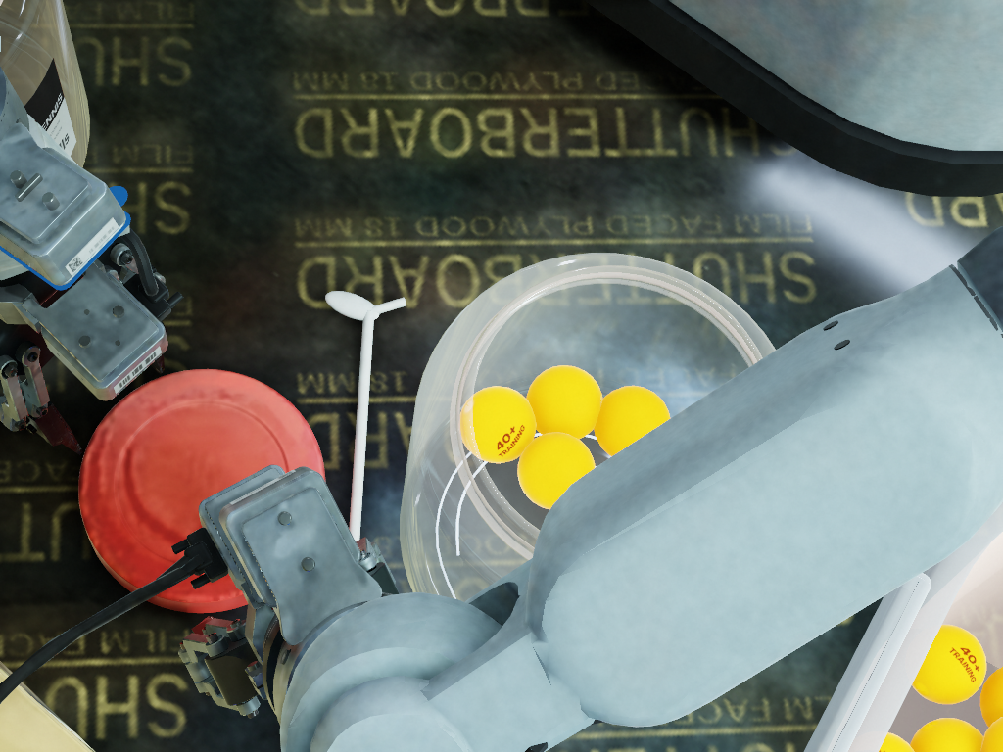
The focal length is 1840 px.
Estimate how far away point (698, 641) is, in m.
0.596
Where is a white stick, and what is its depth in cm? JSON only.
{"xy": [342, 301], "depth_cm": 101.8}
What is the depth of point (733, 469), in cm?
58.5
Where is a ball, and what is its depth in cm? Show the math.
Position in the image: (570, 404)
Edges: (560, 432), (568, 366)
Size in the image = √((568 - 560)² + (432 - 366)²) = 66 px
Actual size ≈ 3.6 cm
Distance from the camera = focal length × actual size / size in the image = 1840 × 3.6 / 66 = 100.4 cm
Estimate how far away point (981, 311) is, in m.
0.588
